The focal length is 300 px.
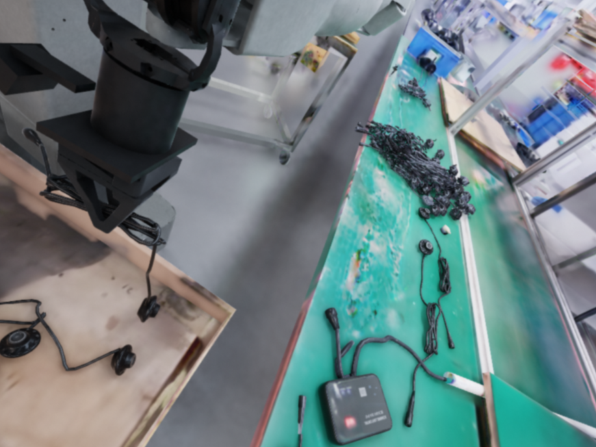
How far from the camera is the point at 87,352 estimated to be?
409 millimetres

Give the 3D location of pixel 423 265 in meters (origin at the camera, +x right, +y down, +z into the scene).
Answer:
(0.297, 0.103, 0.701)

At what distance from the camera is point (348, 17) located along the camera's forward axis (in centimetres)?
33.5

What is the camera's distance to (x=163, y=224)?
3.339 ft

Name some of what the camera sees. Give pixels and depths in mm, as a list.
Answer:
- black cable (430,346): 547 mm
- black control box (368,409): 406 mm
- flat rectangular board (482,131): 1714 mm

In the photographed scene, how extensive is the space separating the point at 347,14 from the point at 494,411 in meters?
0.636

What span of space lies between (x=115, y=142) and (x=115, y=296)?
0.346 meters

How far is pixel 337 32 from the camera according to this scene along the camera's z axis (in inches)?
14.17

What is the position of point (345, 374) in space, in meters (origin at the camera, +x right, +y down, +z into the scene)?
(0.072, 0.229, 0.438)

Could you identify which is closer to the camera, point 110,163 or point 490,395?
point 110,163

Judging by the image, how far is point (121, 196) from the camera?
0.749 ft

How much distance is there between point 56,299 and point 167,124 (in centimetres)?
37.5

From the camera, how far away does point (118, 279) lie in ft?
1.585

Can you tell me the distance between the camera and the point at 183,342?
477 mm

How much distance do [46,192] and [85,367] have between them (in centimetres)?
27.1

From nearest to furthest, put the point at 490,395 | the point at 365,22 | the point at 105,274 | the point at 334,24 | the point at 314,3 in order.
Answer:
the point at 314,3 < the point at 334,24 < the point at 365,22 < the point at 105,274 < the point at 490,395

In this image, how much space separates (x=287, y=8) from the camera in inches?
9.22
